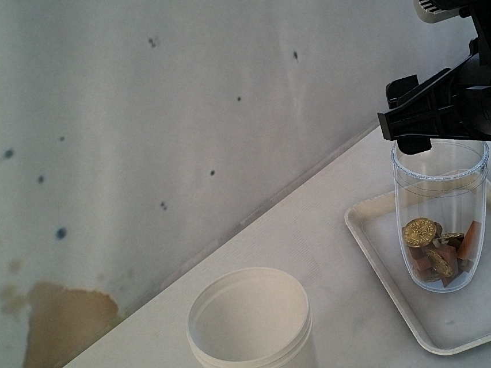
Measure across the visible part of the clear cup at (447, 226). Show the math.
Real span ≈ 8.1 cm
Endpoints: (397, 228), (484, 226)
Apparent span = √((484 − 397)² + (228 − 226)²) = 87 px
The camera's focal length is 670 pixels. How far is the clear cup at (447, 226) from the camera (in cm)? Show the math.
Distance = focal length × real span / apparent span = 670 × 8.1 / 87 = 62.4 cm
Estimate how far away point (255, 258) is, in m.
0.78
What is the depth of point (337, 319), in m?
0.68
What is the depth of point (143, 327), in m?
0.72
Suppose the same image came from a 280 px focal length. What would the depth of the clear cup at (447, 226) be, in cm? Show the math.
Distance = focal length × real span / apparent span = 280 × 8.1 / 87 = 26.1 cm
